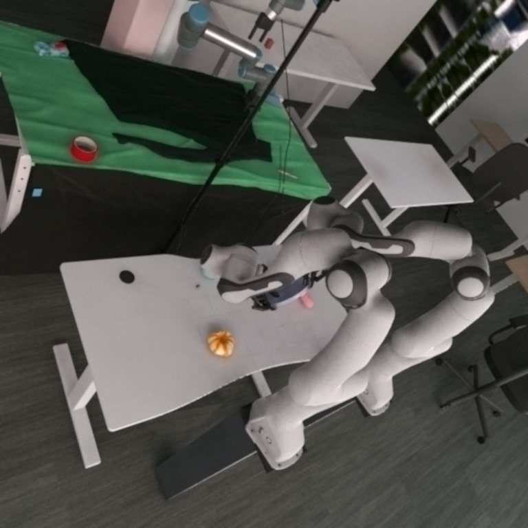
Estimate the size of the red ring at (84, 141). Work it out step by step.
Actual span ≈ 9.2 cm
Edge pixels: (71, 144), (96, 152)
Apparent span = sqrt((96 - 71)^2 + (152 - 144)^2) = 26 px
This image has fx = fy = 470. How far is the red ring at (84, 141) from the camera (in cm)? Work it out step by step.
Depth = focal length * actual span / apparent span = 470 * 9.2 / 26 = 166.3 cm
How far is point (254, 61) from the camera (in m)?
2.206
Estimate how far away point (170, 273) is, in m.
1.800
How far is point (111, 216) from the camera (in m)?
2.061
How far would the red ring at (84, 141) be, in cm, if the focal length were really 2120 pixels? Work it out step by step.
Depth = focal length * actual span / apparent span = 2120 * 9.2 / 26 = 750.2 cm
